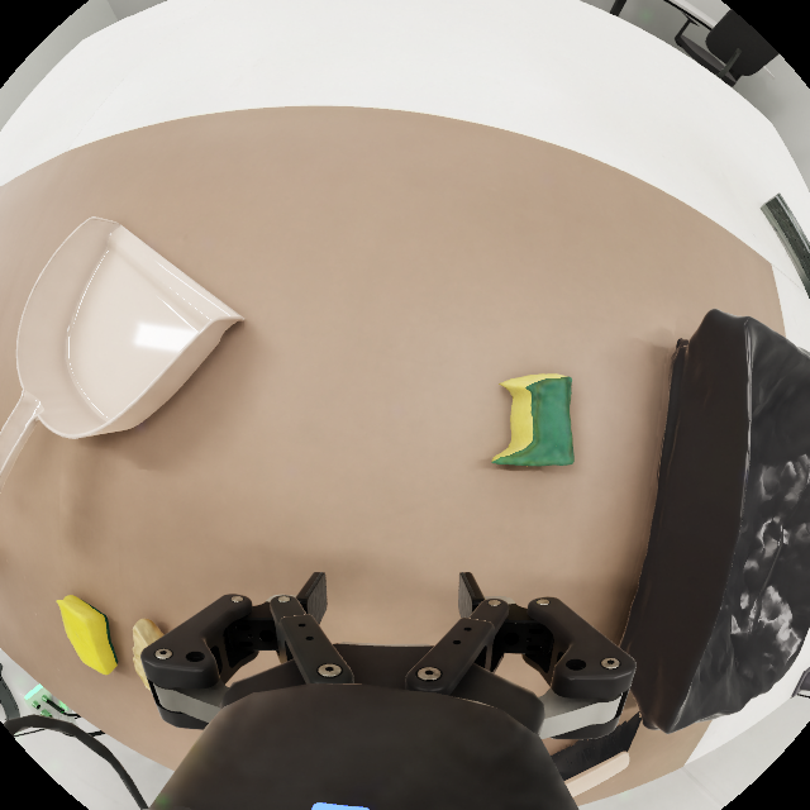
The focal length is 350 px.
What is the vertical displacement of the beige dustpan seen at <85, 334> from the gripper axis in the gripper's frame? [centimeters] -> Up: 17.1 cm
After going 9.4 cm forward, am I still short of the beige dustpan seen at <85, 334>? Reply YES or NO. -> NO
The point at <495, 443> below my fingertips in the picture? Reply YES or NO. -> NO
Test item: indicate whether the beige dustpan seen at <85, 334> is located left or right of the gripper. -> Left
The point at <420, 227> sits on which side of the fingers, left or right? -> Right
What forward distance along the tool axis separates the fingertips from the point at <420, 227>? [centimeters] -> Roughly 7.0 cm
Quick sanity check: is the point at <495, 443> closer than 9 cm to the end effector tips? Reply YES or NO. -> NO
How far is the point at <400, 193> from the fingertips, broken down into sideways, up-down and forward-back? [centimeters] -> Right: 0.3 cm, up: 28.9 cm, forward: 6.9 cm
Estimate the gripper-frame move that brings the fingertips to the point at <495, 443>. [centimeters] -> Right: 7.2 cm, up: 7.6 cm, forward: 7.2 cm
